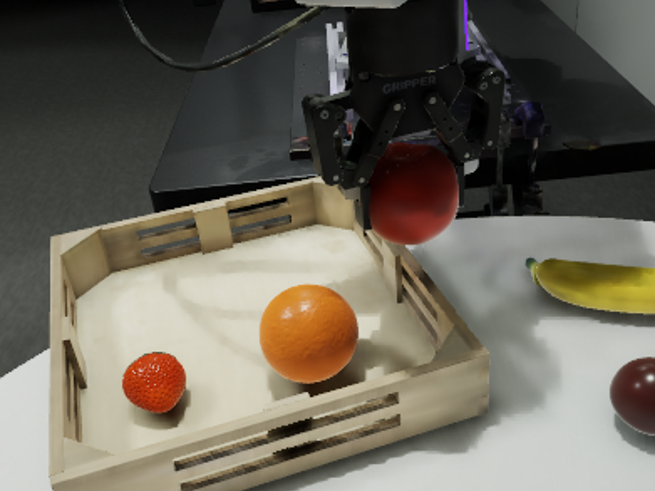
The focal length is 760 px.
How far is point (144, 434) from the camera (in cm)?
52.7
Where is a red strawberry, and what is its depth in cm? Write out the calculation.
Location: (154, 387)
Opposite edges: (122, 382), (185, 382)
Apparent size = 185 - 122 = 63 px
Real size ≈ 4.3 cm
Depth = focal length × real size / apparent size = 760 × 4.3 / 63 = 51.9 cm
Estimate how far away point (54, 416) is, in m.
0.48
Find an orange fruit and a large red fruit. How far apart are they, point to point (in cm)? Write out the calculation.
Orange fruit: pixel (314, 346), depth ≈ 51.7 cm
Large red fruit: pixel (407, 176), depth ≈ 52.4 cm
Gap in the image plane ≈ 13.3 cm
Depth gap = 52.4 - 51.7 = 0.7 cm
Distance = √(gap in the image plane² + depth gap²) = √(13.3² + 0.7²) = 13.3 cm
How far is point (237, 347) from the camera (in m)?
0.60
